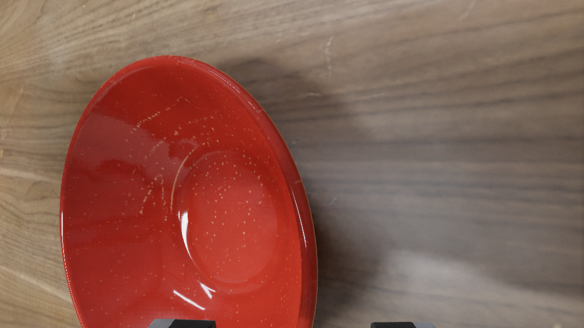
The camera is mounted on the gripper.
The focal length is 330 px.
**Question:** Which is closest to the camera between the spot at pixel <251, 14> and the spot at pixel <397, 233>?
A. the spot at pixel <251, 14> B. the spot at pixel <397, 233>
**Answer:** B

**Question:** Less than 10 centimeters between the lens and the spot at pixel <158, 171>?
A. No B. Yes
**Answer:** A

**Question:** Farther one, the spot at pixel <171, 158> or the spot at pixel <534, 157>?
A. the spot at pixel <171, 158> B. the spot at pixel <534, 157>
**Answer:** A

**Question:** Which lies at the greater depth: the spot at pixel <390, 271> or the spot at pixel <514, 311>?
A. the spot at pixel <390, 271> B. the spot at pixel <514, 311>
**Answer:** A

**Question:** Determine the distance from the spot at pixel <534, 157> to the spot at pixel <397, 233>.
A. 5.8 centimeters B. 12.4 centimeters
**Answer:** A

